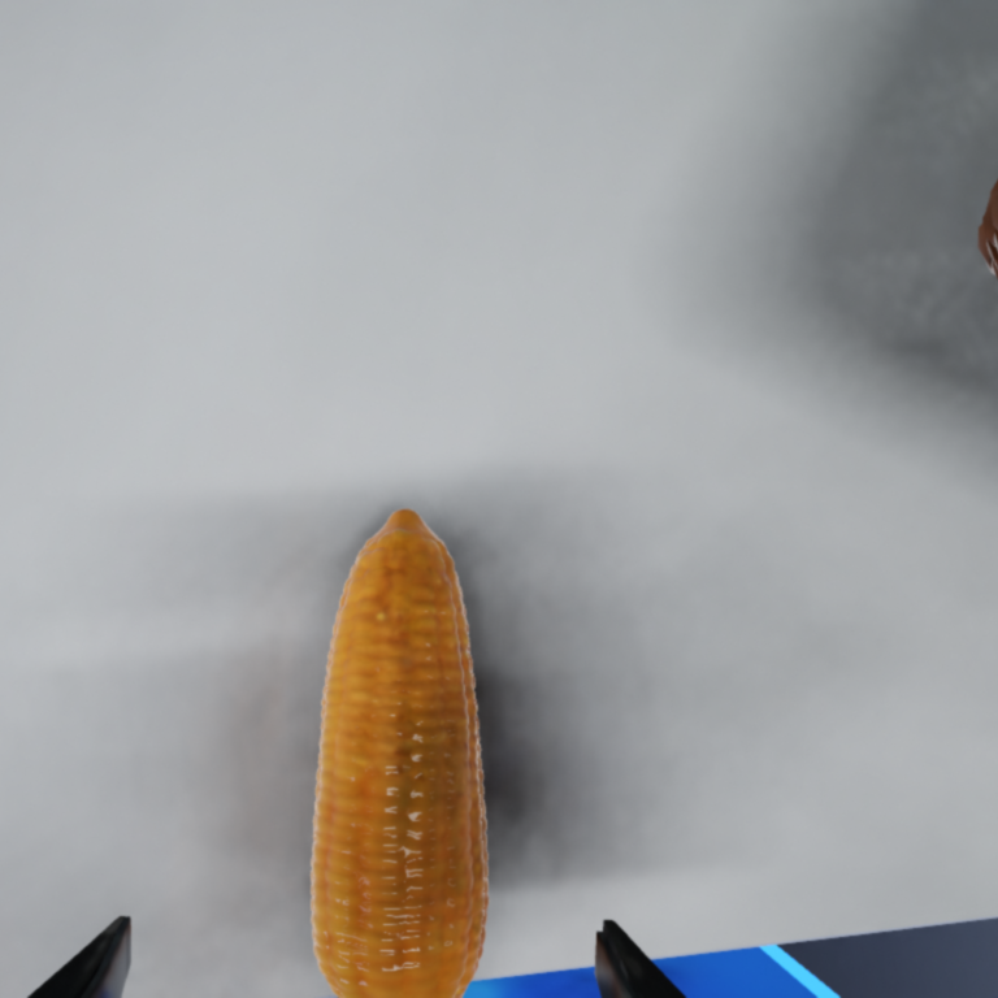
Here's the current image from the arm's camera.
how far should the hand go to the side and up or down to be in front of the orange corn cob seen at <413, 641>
right by 10 millimetres and up by 33 millimetres
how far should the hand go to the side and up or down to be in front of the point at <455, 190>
right by 27 millimetres and up by 170 millimetres
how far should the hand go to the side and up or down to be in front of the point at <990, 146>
right by 226 millimetres and up by 186 millimetres
